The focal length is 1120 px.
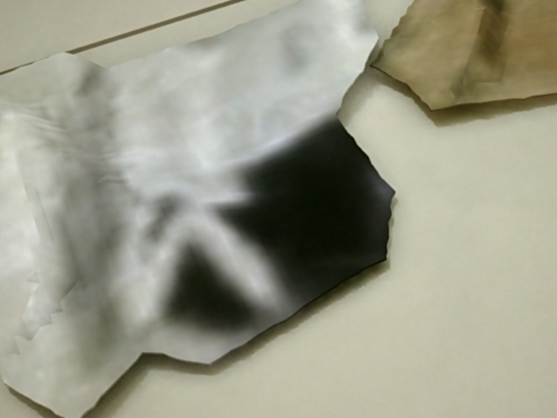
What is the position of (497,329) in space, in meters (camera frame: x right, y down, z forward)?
(0.049, 0.027, 0.247)

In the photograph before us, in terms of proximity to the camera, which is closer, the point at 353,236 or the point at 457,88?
the point at 353,236

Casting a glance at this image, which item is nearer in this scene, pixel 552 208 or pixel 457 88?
pixel 552 208

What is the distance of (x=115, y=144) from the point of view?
317 mm

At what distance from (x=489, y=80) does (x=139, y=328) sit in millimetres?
122

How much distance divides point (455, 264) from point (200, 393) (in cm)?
6.8

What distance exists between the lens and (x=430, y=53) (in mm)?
319

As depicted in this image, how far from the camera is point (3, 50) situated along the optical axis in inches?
14.44

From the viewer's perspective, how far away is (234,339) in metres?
0.252

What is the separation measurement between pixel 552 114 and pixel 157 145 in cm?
10.9

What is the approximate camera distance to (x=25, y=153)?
0.305 m

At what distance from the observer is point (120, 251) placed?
0.275 meters

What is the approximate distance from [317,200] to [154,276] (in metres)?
0.047

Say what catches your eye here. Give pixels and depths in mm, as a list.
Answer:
- brown cardboard scrap (543, 13): 333 mm

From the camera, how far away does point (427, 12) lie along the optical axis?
1.092 ft

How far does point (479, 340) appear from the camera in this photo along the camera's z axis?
0.246 m

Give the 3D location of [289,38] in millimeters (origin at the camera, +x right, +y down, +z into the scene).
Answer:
(3, -51, 332)

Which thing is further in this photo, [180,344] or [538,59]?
[538,59]
